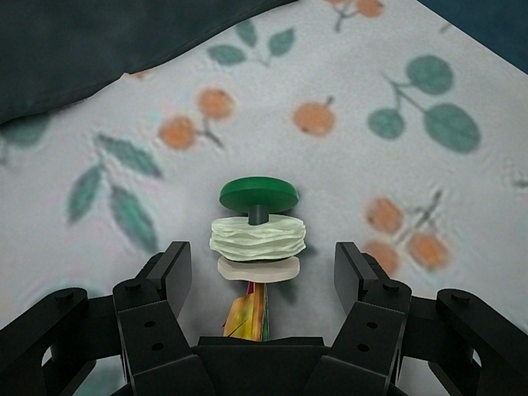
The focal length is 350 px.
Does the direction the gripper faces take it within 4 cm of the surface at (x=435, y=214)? Nope
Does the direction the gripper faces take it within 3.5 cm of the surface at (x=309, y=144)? Nope
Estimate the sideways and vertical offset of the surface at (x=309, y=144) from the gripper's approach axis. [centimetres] 2.6 cm right / 4.6 cm up.
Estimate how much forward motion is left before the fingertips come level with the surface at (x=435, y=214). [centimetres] 3.6 cm.
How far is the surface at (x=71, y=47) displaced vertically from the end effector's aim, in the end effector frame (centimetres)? 10.1 cm up.
